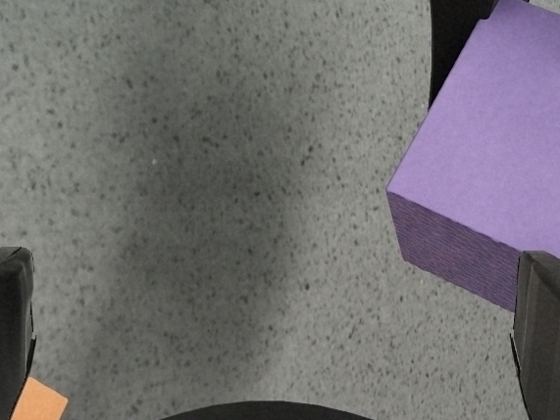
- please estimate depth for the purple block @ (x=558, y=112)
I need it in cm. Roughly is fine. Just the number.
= 25
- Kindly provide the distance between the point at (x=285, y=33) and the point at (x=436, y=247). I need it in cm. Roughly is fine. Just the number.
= 23
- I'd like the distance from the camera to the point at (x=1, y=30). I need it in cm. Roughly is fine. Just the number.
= 38
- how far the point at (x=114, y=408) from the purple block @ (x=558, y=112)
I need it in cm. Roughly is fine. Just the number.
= 23
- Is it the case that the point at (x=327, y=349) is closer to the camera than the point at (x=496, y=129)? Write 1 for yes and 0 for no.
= 0
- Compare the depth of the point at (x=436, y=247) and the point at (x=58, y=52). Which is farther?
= point at (x=58, y=52)
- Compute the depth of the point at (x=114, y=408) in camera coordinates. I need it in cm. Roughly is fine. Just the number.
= 41
